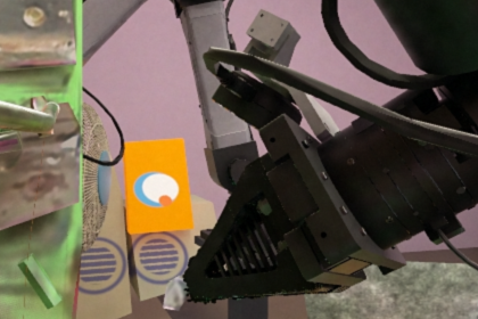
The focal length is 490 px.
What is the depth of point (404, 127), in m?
0.152
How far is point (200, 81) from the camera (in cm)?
66.9
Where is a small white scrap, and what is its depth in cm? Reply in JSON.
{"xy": [178, 292], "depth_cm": 27.3}
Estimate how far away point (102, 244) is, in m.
2.072
